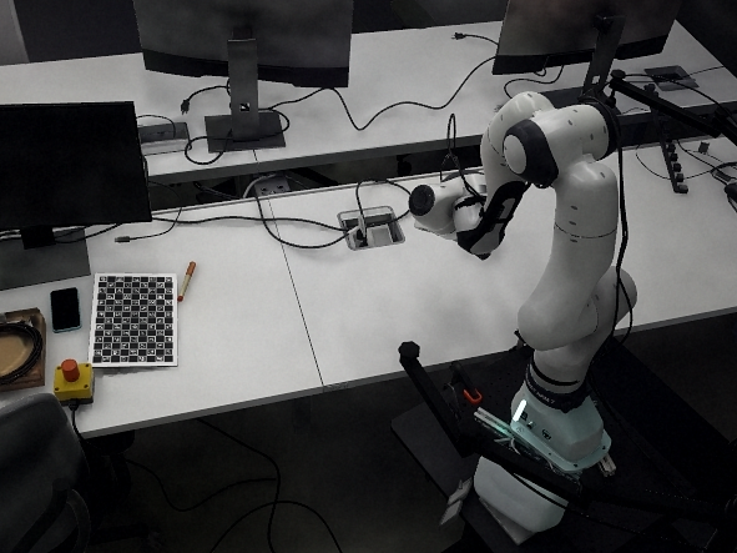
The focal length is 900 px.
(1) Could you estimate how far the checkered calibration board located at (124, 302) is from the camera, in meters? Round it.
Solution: 2.2m
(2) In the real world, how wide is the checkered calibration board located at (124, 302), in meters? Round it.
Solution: 0.2m
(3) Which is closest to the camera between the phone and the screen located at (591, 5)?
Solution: the phone
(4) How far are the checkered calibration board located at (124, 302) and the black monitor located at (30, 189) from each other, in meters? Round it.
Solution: 0.3m
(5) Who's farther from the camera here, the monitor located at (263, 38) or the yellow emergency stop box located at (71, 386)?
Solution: the monitor
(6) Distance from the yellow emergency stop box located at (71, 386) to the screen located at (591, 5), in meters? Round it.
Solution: 1.8m
